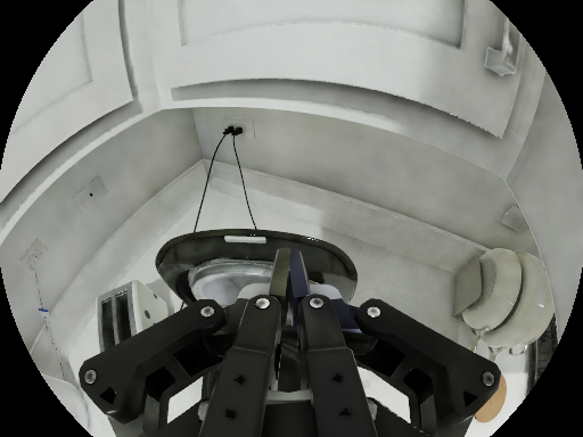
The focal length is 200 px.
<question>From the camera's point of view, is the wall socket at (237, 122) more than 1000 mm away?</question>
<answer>No.</answer>
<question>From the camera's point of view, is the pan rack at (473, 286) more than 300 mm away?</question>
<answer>Yes.</answer>
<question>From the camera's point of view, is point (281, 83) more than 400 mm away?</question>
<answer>No.</answer>
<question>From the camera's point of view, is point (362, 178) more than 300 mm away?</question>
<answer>Yes.</answer>
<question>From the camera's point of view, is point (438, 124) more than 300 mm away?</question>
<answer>No.</answer>
